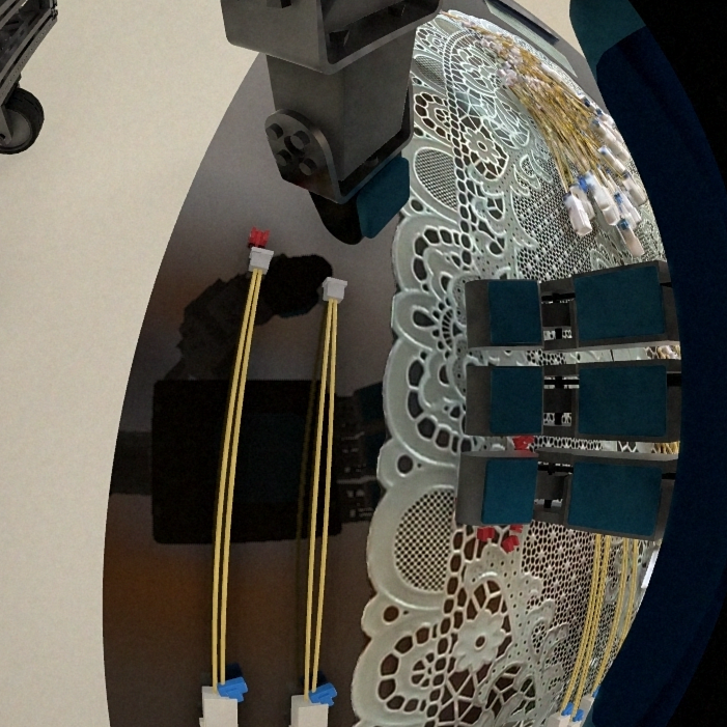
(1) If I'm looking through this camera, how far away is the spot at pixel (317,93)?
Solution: 62 mm
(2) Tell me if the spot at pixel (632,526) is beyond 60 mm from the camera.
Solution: Yes
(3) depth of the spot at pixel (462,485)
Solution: 125 mm
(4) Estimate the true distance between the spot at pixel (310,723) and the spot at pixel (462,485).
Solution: 98 mm
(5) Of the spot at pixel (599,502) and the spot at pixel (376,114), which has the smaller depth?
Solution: The spot at pixel (376,114)
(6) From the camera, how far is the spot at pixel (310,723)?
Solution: 86 mm
